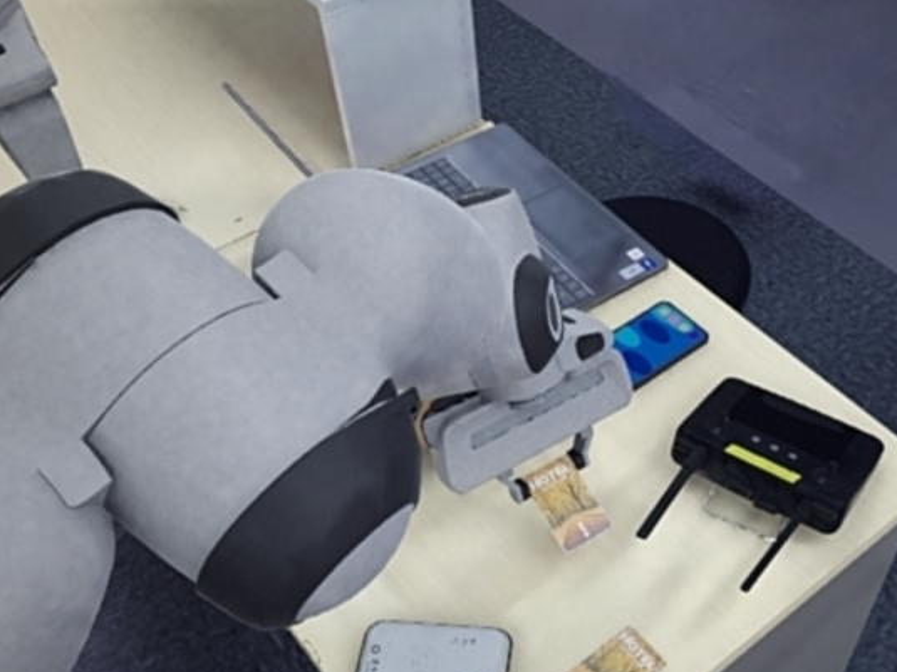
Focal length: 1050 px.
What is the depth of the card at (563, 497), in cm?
100.2
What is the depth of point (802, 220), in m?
2.45
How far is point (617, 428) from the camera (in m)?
1.13
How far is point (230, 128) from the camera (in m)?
1.46
